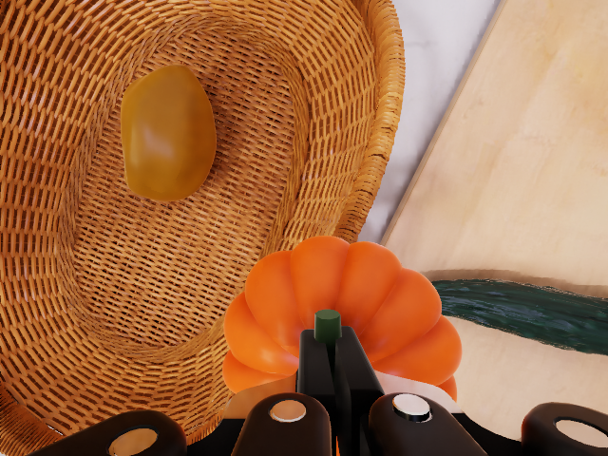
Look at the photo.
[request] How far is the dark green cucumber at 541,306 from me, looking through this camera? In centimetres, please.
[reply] 17.7 cm.
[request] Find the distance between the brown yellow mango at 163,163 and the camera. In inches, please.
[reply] 7.8 in.
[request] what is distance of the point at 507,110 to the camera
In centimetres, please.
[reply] 20.9 cm.
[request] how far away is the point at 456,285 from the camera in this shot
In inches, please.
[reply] 7.6 in.
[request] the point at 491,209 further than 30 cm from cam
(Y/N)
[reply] N.
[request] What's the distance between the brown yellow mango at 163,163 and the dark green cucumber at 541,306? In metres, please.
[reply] 0.250 m.
